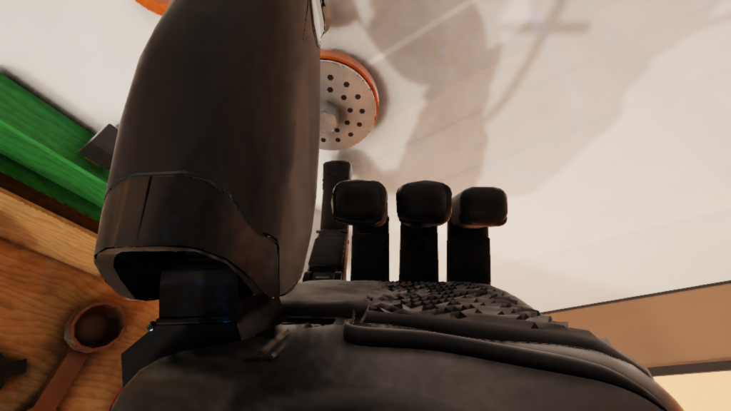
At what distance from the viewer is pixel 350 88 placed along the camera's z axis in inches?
5.74

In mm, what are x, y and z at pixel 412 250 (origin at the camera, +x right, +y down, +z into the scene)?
(20, 19, 130)

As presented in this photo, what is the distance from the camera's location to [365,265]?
13.1 cm

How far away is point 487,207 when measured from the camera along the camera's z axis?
0.322 ft

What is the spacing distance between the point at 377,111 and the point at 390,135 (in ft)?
0.09

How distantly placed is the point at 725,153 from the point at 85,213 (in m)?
0.42

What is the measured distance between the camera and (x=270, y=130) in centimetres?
4.6

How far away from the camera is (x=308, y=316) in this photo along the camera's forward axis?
0.07 meters

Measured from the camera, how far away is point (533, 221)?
0.777 ft

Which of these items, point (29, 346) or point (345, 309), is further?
point (29, 346)

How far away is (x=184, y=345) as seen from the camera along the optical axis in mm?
48

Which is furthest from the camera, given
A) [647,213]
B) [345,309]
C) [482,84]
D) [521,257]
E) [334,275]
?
[521,257]

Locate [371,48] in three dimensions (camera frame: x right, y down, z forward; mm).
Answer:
(3, -74, 146)

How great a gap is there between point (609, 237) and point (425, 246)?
0.687 ft

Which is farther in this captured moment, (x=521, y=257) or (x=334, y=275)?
(x=521, y=257)

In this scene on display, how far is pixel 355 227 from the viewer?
13.6 cm

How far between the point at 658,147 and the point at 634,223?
0.257 ft
